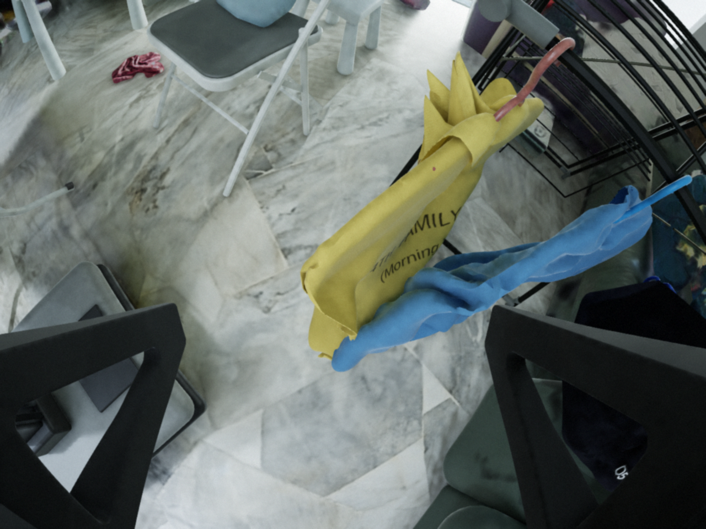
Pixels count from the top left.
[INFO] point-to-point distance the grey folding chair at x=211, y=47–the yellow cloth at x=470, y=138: 68 cm
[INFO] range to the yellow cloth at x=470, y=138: 27 cm
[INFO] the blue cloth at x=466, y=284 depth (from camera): 30 cm
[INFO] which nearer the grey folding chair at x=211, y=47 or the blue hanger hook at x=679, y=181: The blue hanger hook
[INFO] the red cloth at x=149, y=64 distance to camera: 103 cm
